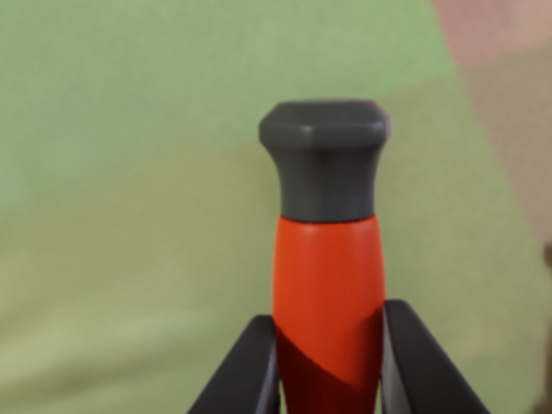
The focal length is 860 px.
The spot at pixel (238, 250) closer than the spot at pixel (354, 201)?

no

Could you estimate how far the spot at pixel (459, 339) is from the camera?

17.0 centimetres

What's the length of the vector from the spot at pixel (241, 82) to the spot at pixel (238, 250)?

3.3 centimetres

The spot at pixel (108, 295): more than 10 centimetres from the lens or not?

yes

